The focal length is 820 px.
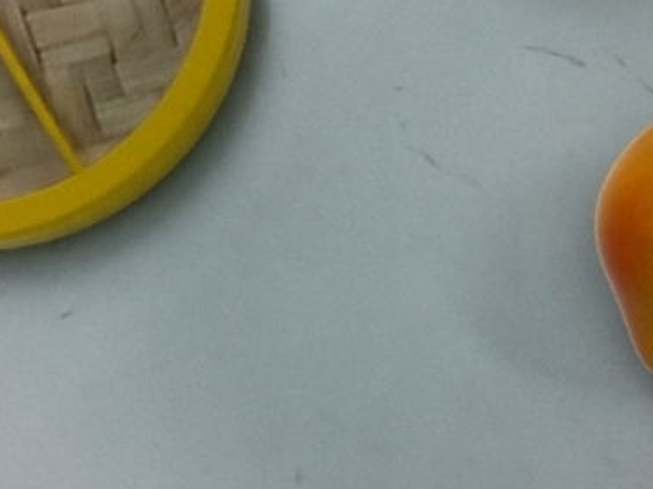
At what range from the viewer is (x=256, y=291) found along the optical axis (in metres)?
0.33

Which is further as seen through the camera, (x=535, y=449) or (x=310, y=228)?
(x=310, y=228)

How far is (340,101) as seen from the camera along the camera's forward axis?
1.110 feet

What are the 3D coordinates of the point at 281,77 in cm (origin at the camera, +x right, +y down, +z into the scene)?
(-1.9, -7.0, 34.4)

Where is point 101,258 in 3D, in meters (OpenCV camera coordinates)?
(-0.091, 0.005, 0.340)

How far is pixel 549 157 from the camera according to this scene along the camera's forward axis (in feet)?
1.05

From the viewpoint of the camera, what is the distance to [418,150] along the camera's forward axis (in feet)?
1.08

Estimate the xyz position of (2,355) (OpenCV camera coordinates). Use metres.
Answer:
(-0.129, 0.044, 0.338)

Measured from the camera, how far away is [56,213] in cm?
32.7

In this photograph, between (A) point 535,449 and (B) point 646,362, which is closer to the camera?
(B) point 646,362

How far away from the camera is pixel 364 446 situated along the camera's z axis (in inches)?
12.21

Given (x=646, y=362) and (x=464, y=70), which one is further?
(x=464, y=70)

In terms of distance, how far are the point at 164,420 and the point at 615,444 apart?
0.17 m

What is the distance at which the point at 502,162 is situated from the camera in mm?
323

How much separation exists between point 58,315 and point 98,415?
4.3 centimetres

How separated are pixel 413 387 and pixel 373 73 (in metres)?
0.13

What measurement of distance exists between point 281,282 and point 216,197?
0.04 metres

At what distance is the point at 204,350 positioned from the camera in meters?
0.33

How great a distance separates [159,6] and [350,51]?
0.08 meters

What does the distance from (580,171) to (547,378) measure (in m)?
0.08

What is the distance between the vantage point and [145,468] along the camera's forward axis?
32.1 cm

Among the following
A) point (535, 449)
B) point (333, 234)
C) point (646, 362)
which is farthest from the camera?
point (333, 234)

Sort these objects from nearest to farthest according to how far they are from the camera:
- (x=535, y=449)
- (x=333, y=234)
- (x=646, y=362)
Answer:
1. (x=646, y=362)
2. (x=535, y=449)
3. (x=333, y=234)
